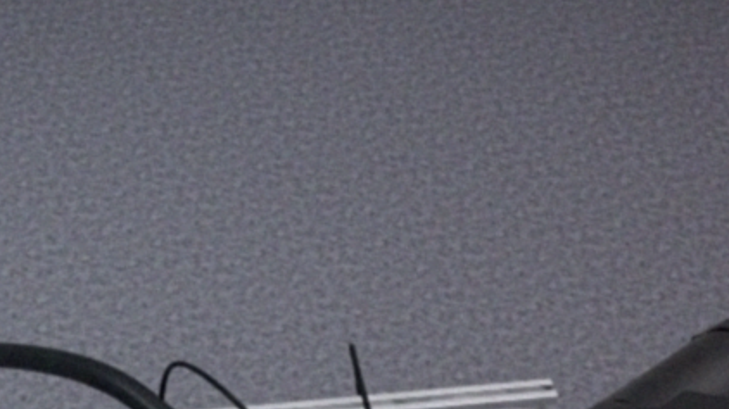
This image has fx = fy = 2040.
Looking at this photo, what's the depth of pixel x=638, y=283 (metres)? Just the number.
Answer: 2.59
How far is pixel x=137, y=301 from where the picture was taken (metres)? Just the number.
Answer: 2.51
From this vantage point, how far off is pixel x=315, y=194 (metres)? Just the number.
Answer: 2.73
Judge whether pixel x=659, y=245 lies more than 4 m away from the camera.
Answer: No.
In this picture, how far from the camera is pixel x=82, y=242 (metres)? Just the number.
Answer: 2.61
